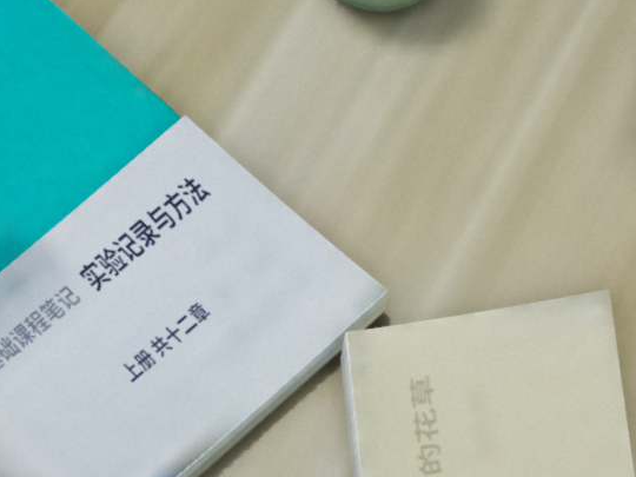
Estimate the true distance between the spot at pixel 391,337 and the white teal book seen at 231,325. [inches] Straight-line distance, the spot at pixel 391,337 to the white teal book seen at 231,325: 3.0in.
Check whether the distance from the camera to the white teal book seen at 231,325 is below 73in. yep
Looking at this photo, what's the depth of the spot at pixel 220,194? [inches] The scene depth at the spot at pixel 220,194 is 45.8in.
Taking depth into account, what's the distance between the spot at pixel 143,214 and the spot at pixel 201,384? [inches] The direct distance between the spot at pixel 143,214 and the spot at pixel 201,384 works out to 3.8in.
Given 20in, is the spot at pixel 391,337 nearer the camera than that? nope
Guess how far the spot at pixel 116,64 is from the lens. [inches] From the lens, the spot at pixel 116,64 is about 47.2in away.
